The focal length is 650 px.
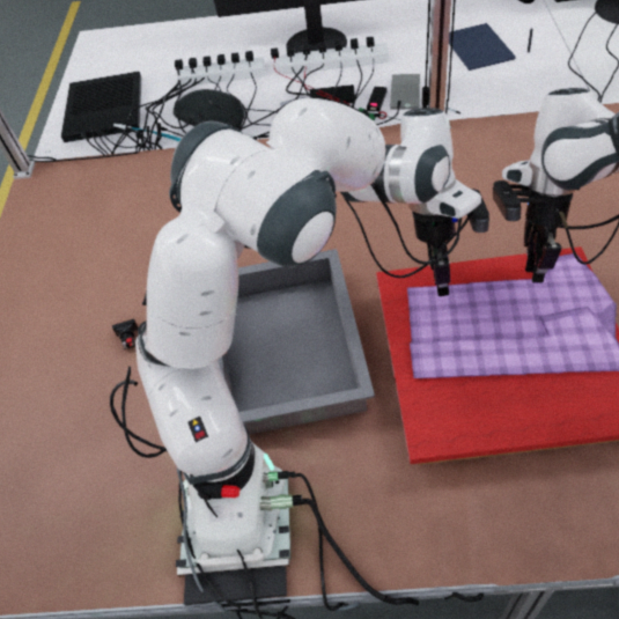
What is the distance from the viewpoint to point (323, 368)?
1.349 metres

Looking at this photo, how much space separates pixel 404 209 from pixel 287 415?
0.634 metres

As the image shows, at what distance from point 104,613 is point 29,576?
0.157 metres

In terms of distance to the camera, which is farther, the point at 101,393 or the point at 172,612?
the point at 101,393

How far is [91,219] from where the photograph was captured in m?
1.704

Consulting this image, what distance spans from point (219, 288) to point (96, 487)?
691 millimetres

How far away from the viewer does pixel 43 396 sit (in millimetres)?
1390

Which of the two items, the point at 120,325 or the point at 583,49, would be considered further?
the point at 583,49

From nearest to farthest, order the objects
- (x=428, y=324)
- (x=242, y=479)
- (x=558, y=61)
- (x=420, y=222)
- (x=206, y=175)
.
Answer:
(x=206, y=175), (x=242, y=479), (x=420, y=222), (x=428, y=324), (x=558, y=61)

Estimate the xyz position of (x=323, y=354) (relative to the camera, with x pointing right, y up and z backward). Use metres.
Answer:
(0.029, -0.094, -1.370)

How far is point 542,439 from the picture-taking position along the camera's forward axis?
44.59 inches

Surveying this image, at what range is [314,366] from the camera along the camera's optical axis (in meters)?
1.355

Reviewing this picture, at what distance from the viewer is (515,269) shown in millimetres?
1361

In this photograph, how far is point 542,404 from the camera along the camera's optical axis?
1.171m

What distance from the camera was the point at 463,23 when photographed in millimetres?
2087

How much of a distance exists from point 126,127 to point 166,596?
127.9cm

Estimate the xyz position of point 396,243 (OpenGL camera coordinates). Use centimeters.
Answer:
(20.6, 15.7, -153.9)
